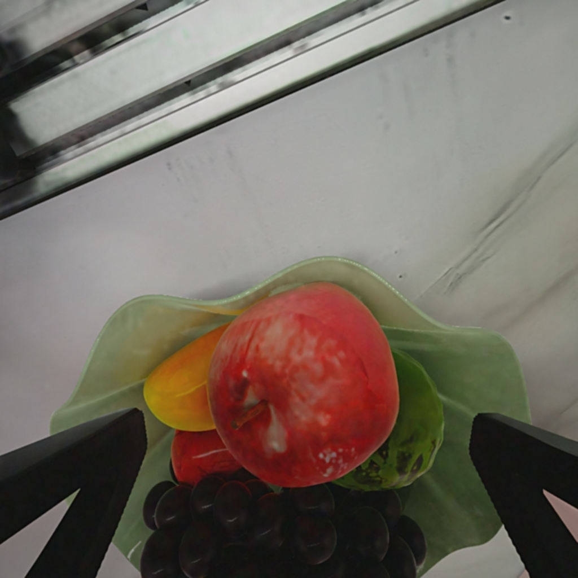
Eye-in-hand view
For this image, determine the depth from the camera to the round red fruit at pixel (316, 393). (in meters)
Approx. 0.079 m
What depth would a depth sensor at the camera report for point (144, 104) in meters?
Approx. 0.145 m
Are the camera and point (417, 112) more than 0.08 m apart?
Yes
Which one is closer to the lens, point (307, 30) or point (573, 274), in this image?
Point (307, 30)
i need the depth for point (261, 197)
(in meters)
Approx. 0.153 m
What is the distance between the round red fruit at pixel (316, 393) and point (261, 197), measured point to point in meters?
Approx. 0.107 m
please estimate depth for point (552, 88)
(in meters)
Approx. 0.135 m
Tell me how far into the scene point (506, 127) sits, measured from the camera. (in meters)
Approx. 0.141 m
